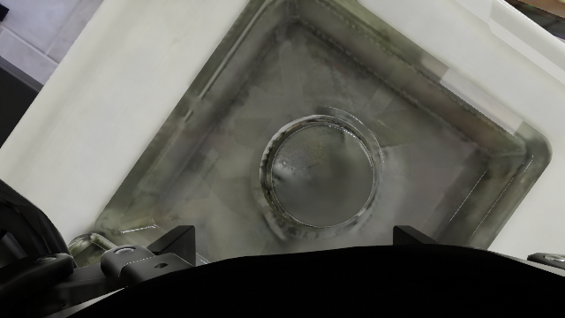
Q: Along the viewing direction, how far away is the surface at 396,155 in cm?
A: 22.0 centimetres.
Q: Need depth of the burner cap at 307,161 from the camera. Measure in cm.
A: 18.7 centimetres.
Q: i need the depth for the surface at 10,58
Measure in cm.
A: 110.3 centimetres.
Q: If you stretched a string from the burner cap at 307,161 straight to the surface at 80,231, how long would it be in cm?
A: 15.8 centimetres.
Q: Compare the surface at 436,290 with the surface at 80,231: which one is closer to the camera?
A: The surface at 436,290.
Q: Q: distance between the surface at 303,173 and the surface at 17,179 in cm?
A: 17.9 centimetres.
